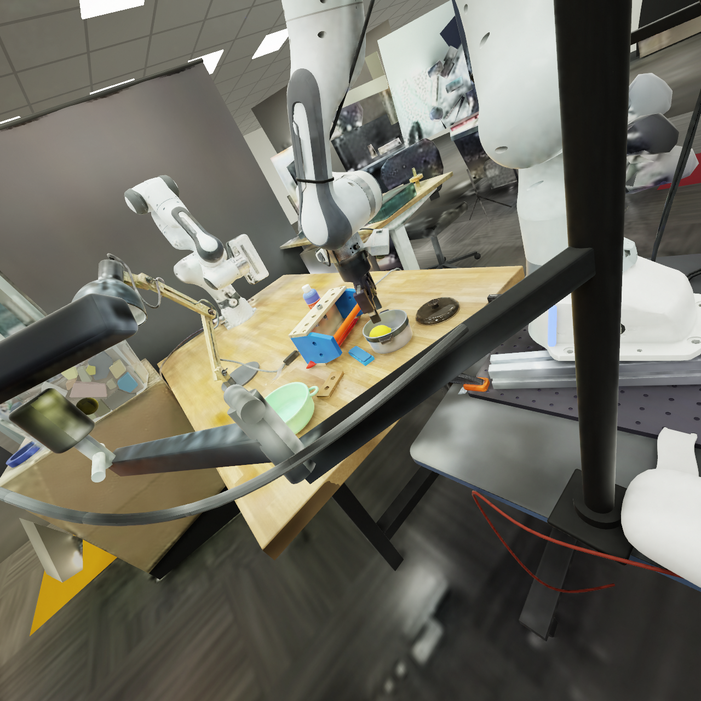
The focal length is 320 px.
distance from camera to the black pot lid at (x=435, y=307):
86.8 cm
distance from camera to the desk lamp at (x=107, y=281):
78.0 cm
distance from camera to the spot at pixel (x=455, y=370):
18.7 cm
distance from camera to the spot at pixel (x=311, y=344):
88.7 cm
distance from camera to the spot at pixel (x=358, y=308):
98.1 cm
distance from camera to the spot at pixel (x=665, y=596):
81.5 cm
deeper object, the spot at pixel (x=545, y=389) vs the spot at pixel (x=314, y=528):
the spot at pixel (x=314, y=528)
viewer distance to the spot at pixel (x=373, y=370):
80.3 cm
